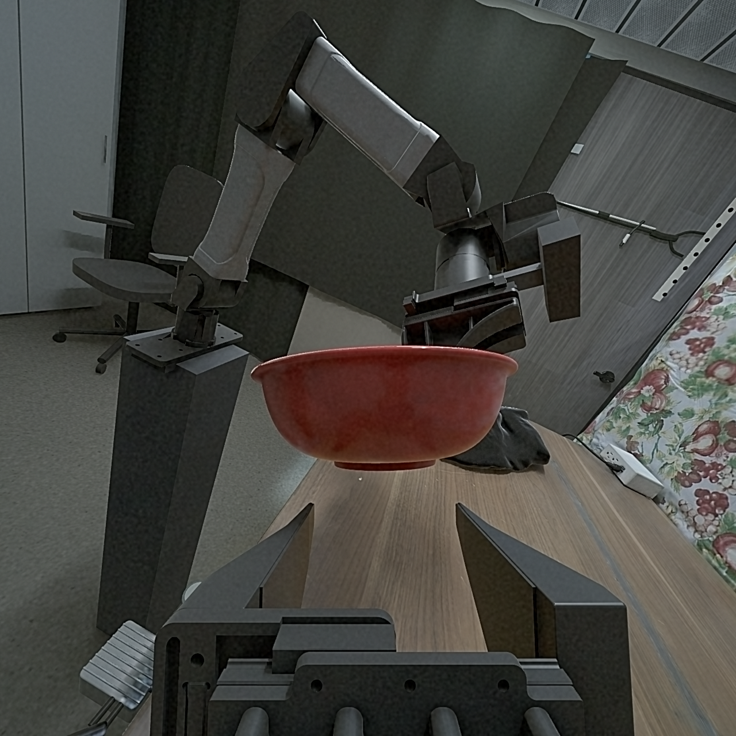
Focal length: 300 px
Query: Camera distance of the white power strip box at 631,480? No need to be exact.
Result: 74 cm
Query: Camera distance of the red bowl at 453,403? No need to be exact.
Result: 14 cm
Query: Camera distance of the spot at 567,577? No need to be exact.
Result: 10 cm
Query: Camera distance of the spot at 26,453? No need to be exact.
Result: 113 cm
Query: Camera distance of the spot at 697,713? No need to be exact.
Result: 31 cm
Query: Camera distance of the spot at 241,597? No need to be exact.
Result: 9 cm
